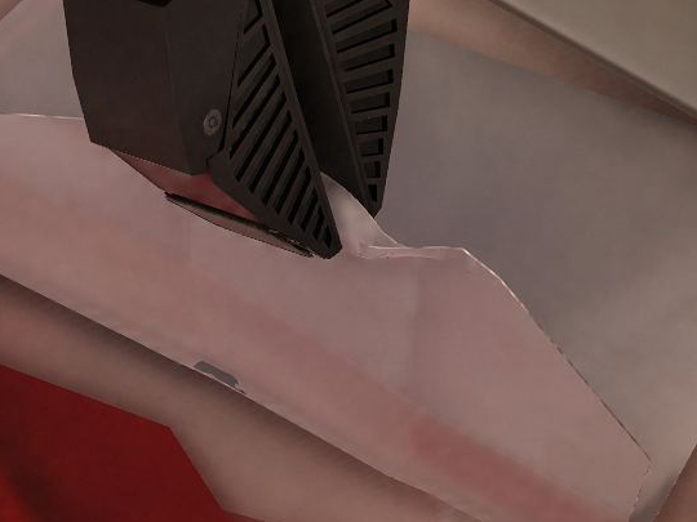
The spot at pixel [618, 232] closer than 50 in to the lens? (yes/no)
Yes
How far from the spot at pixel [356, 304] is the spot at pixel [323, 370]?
1.4 in
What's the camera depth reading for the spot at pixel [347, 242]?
21.1 in
